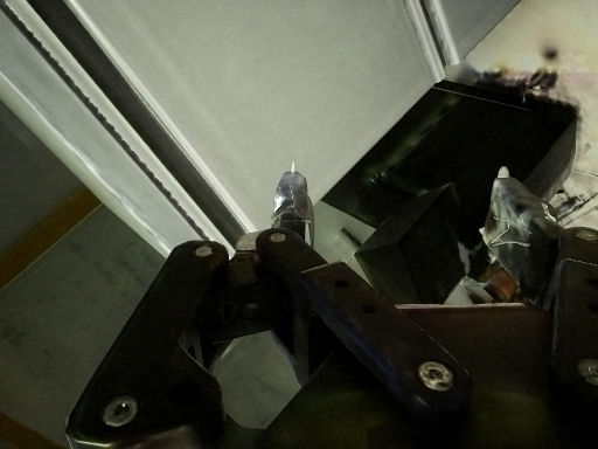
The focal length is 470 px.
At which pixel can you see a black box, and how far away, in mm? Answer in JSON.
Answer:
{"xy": [412, 250], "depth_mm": 869}

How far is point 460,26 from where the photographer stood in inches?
20.05

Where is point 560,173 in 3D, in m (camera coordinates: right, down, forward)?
(0.623, -0.121, 1.111)

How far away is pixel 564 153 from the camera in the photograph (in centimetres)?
108.5

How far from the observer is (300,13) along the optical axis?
0.40 meters

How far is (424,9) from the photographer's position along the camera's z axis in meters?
0.50

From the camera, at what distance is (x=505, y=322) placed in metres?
0.09

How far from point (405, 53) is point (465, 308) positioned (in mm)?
434

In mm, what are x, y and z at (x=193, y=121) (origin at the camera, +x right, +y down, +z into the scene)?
(-84, -82, 370)

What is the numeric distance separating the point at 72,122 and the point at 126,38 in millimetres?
71

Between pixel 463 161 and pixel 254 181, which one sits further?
pixel 463 161

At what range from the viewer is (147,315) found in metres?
0.09

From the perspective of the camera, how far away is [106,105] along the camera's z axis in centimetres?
33.3

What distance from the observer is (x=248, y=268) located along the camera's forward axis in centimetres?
11.7

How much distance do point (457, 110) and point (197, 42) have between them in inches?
36.79

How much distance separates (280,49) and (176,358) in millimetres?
361

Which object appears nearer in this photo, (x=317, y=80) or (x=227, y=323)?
(x=227, y=323)

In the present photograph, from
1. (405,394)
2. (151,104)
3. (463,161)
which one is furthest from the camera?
(463,161)
